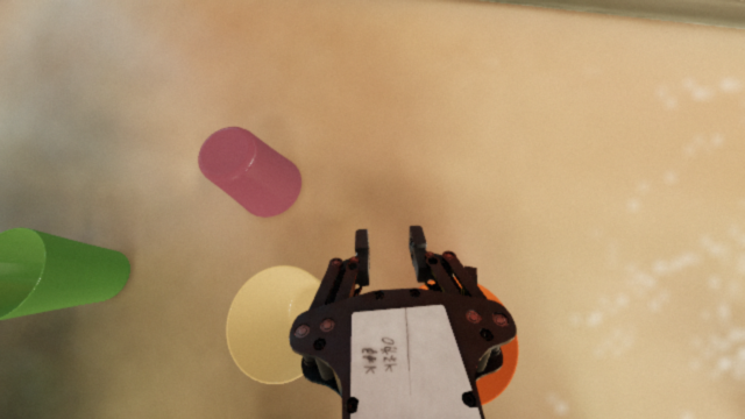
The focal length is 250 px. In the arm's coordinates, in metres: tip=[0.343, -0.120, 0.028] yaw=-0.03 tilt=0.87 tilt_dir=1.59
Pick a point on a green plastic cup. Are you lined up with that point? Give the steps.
Green plastic cup: pixel (47, 257)
Where the gripper would land if lowered straight down: (392, 257)
Offset right in the picture ≈ -0.293 m
Offset up in the picture ≈ 0.012 m
Picture right, in the arm's axes = (cos(yaw), sin(yaw)) = (cos(-0.03), sin(-0.03)) = (1.000, -0.030)
Picture up, in the arm's axes = (-sin(yaw), cos(yaw)) = (0.030, 1.000)
Move = offset right · picture right + offset up · picture up = -0.293 · (1.000, -0.030) + 0.012 · (0.030, 1.000) = (-0.293, 0.021) m
Target = tip + move = (0.343, -0.120) + (-0.293, 0.021) = (0.050, -0.099) m
Distance to move = √((-0.293)² + 0.021²) = 0.294 m
Lined up (within 0.02 m)? 0.294 ≥ 0.02, so no
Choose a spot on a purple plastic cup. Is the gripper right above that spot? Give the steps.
Purple plastic cup: pixel (242, 153)
Where the gripper would land if lowered straight down: (392, 257)
Offset right in the picture ≈ -0.125 m
Offset up in the picture ≈ 0.093 m
Picture right, in the arm's axes = (cos(yaw), sin(yaw)) = (cos(-0.03), sin(-0.03)) = (1.000, -0.030)
Picture up, in the arm's axes = (-sin(yaw), cos(yaw)) = (0.030, 1.000)
Move = offset right · picture right + offset up · picture up = -0.125 · (1.000, -0.030) + 0.093 · (0.030, 1.000) = (-0.122, 0.097) m
Target = tip + move = (0.343, -0.120) + (-0.122, 0.097) = (0.221, -0.023) m
Distance to move = √((-0.122)² + 0.097²) = 0.156 m
Lined up (within 0.02 m)? 0.156 ≥ 0.02, so no
